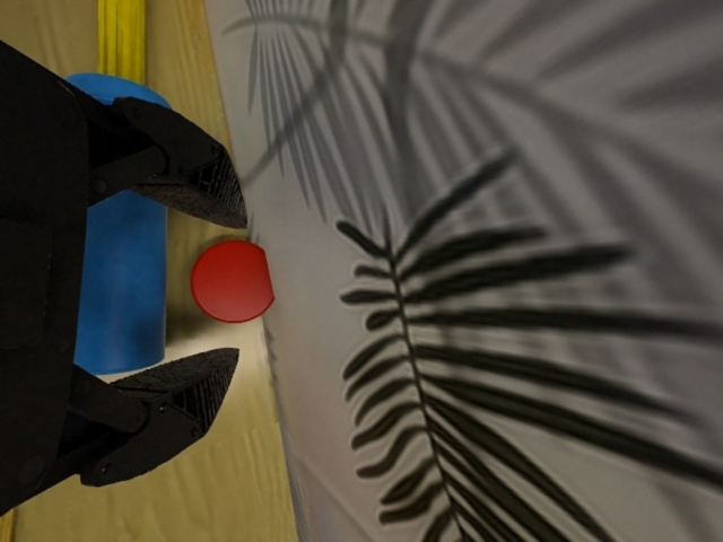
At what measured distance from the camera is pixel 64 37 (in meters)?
0.214

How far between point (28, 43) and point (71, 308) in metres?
0.247

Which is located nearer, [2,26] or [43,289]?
[43,289]

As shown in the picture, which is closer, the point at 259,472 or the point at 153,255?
the point at 153,255

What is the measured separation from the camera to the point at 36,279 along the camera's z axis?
59 millimetres

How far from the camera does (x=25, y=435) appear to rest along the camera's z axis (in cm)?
6.1

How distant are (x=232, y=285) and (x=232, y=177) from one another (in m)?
0.082

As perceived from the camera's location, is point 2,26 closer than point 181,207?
No

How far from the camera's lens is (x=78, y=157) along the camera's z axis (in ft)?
0.225

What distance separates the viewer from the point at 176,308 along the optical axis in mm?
236

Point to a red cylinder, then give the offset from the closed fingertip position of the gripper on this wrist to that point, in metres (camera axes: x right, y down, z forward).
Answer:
(225, 277), offset (-0.016, -0.006, 0.018)

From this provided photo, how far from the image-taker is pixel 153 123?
10.7cm

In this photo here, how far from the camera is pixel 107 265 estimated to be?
0.180m

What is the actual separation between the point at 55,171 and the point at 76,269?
19mm

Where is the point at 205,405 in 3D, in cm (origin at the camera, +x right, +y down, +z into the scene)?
(-6.7, 5.8, 14.5)

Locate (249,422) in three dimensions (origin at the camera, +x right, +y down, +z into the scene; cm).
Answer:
(-8.4, 11.4, 25.4)

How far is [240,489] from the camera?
0.250 metres

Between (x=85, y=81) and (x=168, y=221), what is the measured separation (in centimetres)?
8.8
